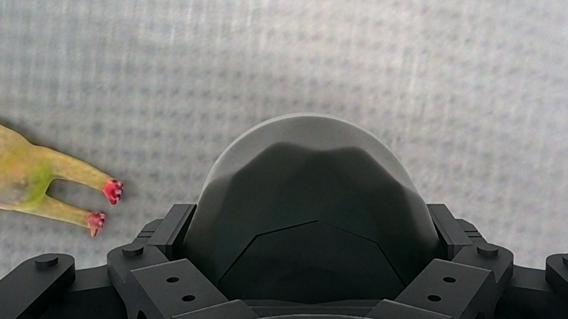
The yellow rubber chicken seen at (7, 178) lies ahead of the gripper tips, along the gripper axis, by 9.7 cm.
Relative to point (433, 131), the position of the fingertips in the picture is lower.
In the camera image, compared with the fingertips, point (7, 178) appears higher.
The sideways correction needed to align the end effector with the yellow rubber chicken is 14.5 cm left.
